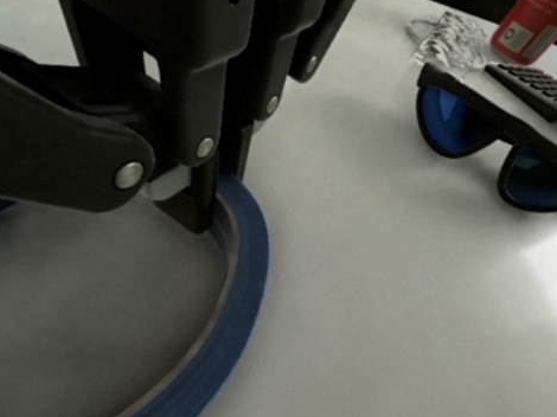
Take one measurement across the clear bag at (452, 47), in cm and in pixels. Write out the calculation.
Physical span ≈ 5.4 cm
Edge pixels: (429, 34), (473, 60)
Span in pixels = sqrt((473 - 429)^2 + (60 - 34)^2) = 51 px
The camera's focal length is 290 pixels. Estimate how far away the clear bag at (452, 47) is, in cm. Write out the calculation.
Depth = focal length * physical span / span in pixels = 290 * 5.4 / 51 = 30.7 cm
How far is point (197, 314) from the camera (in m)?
0.090
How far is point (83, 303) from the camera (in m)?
0.083
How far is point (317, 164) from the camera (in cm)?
14.8
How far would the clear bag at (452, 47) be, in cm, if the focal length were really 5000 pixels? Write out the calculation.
Depth = focal length * physical span / span in pixels = 5000 * 5.4 / 51 = 529.4 cm
